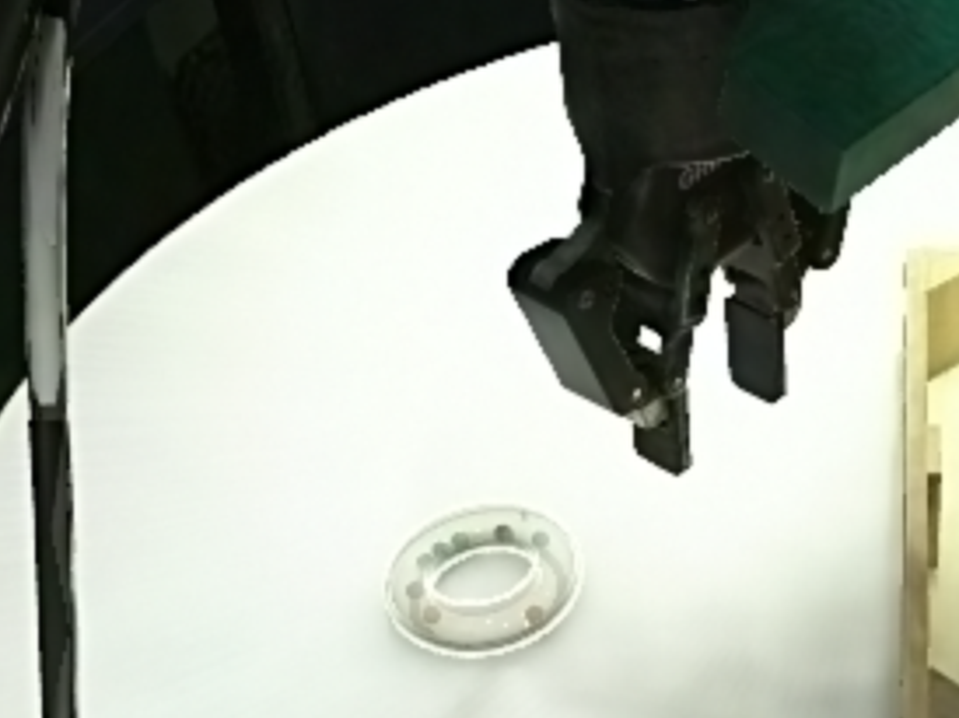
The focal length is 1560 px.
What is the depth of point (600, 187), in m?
0.45
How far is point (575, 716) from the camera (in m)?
0.60
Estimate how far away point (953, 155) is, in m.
0.88
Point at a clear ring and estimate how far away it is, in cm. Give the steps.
Position in the image: (453, 534)
Opposite edges: (385, 597), (580, 558)
Size in pixels = sqrt((580 - 385)**2 + (597 - 558)**2) = 199 px
Physical size ~ 8.1 cm
Distance from the camera = focal length * physical size / size in pixels = 1560 * 8.1 / 199 = 63.5 cm
